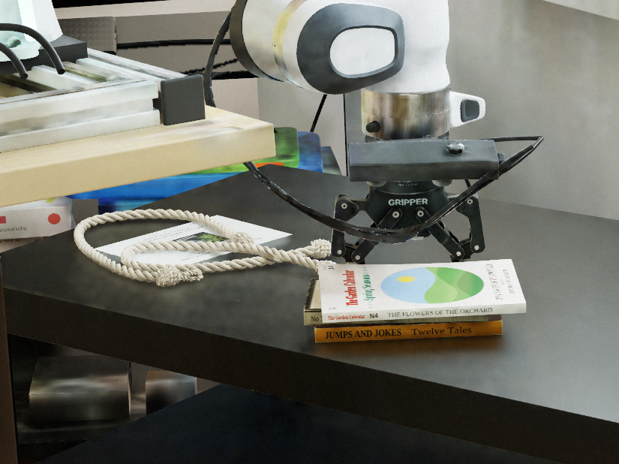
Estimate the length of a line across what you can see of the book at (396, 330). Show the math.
True span ≈ 18.0 cm
Edges: (315, 336), (502, 324)
Apparent span = √((502 - 315)² + (336 - 324)²) = 187 px
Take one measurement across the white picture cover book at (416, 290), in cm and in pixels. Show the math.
True span ≈ 19.3 cm
Edges: (319, 293), (521, 288)
Apparent span = √((521 - 319)² + (293 - 288)²) = 202 px
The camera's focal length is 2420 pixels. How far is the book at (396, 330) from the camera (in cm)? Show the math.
Depth = focal length × true span / apparent span = 2420 × 18.0 / 187 = 232.9 cm
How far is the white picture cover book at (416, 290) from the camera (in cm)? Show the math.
Depth = focal length × true span / apparent span = 2420 × 19.3 / 202 = 231.2 cm
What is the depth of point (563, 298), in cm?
242.9
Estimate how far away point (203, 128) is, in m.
1.964
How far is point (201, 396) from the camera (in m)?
2.873
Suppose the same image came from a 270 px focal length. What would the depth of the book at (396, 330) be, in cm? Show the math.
Depth = focal length × true span / apparent span = 270 × 18.0 / 187 = 26.0 cm
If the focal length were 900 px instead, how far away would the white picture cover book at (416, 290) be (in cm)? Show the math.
Depth = focal length × true span / apparent span = 900 × 19.3 / 202 = 86.0 cm
